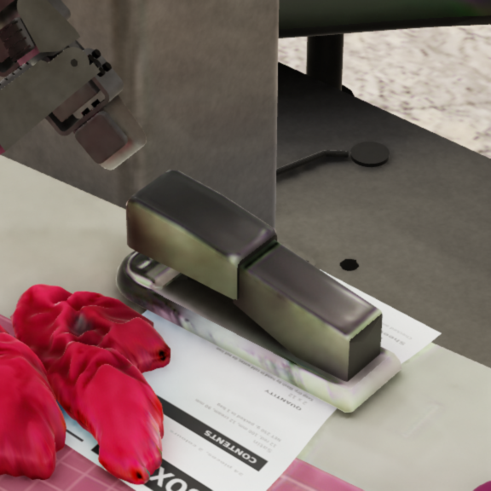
> how wide the black stapler is, in metres? Number only.
0.050
> Quick question, how long is the black stapler, in metres? Number only.
0.129
> How far from the camera would you say the black stapler is, in metres? Number only.
0.867
> how far apart the black stapler at 212,275 and the red scrunchie at 98,355
[metres] Number only.
0.060
